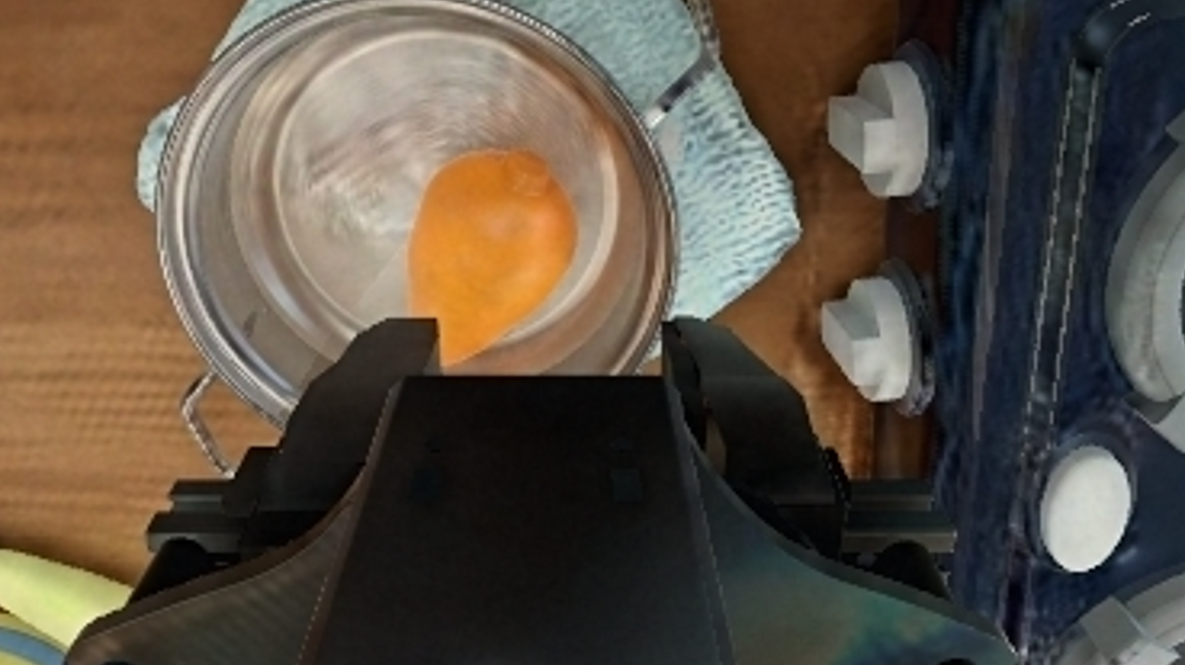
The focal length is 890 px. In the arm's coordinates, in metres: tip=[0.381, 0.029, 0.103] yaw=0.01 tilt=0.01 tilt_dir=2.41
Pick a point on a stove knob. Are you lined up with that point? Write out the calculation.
Stove knob: at (855, 326)
Spot straight below the gripper: (555, 256)
Offset right in the image ≈ 0.067 m
Offset up in the image ≈ -0.011 m
Image right, in the arm's axes = (cos(yaw), sin(yaw)) = (cos(0.01), sin(0.01)) = (1.000, 0.010)
Image up, in the arm's axes = (-sin(yaw), cos(yaw)) = (-0.010, 1.000)
Move = offset right × image right + offset up × image up = 0.067 × (1.000, 0.010) + (-0.011) × (-0.010, 1.000) = (0.067, -0.010) m
New position = tip + move = (0.381, 0.029) + (0.067, -0.010) = (0.448, 0.019) m
Distance to move = √(0.067² + (-0.010)²) = 0.068 m
Lined up (within 0.02 m)? 0.068 ≥ 0.02, so no
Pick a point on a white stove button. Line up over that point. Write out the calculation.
White stove button: at (1077, 489)
Spot straight below the gripper: (555, 256)
Offset right in the image ≈ 0.105 m
Offset up in the image ≈ -0.033 m
Image right, in the arm's axes = (cos(yaw), sin(yaw)) = (cos(0.01), sin(0.01)) = (1.000, 0.010)
Image up, in the arm's axes = (-sin(yaw), cos(yaw)) = (-0.010, 1.000)
Move = offset right × image right + offset up × image up = 0.105 × (1.000, 0.010) + (-0.033) × (-0.010, 1.000) = (0.105, -0.032) m
New position = tip + move = (0.381, 0.029) + (0.105, -0.032) = (0.486, -0.003) m
Distance to move = √(0.105² + (-0.032)²) = 0.110 m
Already lined up (within 0.02 m)? 0.110 ≥ 0.02, so no
